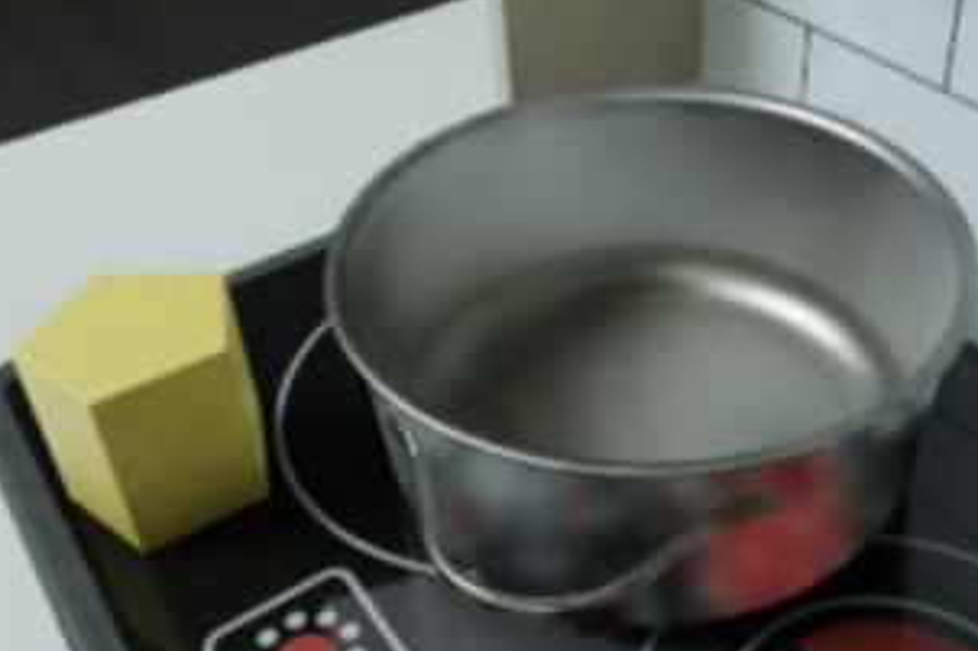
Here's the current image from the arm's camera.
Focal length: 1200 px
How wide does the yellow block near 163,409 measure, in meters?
about 0.04 m
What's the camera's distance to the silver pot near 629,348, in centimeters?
about 28 cm
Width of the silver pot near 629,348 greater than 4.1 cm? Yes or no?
yes
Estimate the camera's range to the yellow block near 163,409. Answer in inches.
about 9 in
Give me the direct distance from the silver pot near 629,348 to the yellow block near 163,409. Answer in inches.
about 4 in
